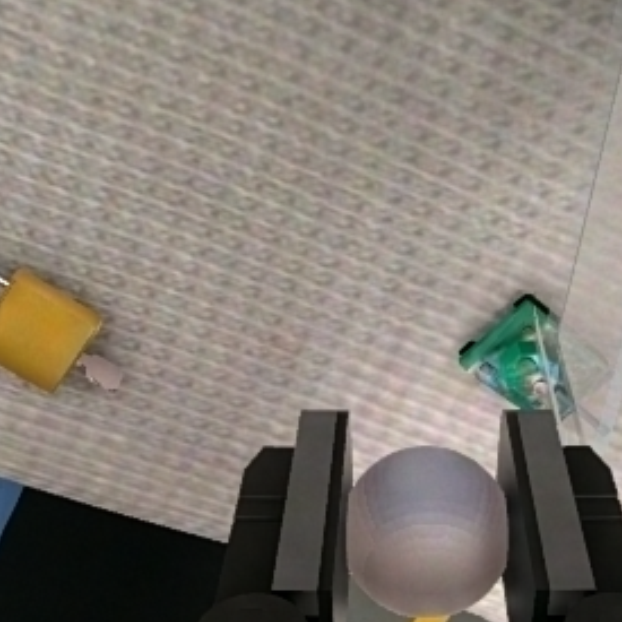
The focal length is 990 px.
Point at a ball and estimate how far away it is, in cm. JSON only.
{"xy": [417, 512], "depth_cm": 12.7}
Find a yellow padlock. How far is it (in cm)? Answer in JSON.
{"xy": [46, 320], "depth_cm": 36.2}
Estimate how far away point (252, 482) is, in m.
0.130
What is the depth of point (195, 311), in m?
0.375
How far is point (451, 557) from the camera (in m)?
0.127
